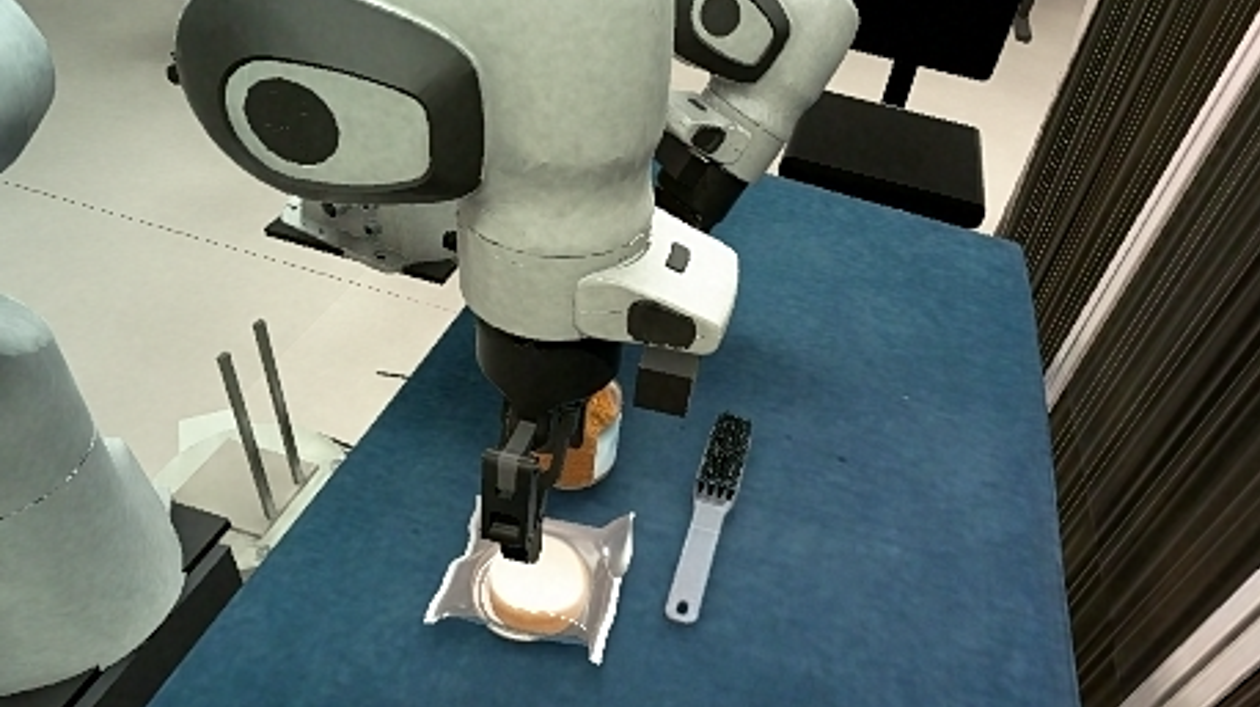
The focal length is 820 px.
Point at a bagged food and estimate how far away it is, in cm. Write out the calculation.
Pixel: (584, 562)
Endpoints: (465, 551), (618, 588)
Span in the image = √((618 − 465)² + (588 − 551)²) = 157 px
Actual span ≈ 11.7 cm
Distance from the camera = focal length × actual span / span in the image = 820 × 11.7 / 157 = 61.1 cm
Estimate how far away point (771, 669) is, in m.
0.59
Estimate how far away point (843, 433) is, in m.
0.79
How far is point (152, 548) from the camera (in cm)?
54.4
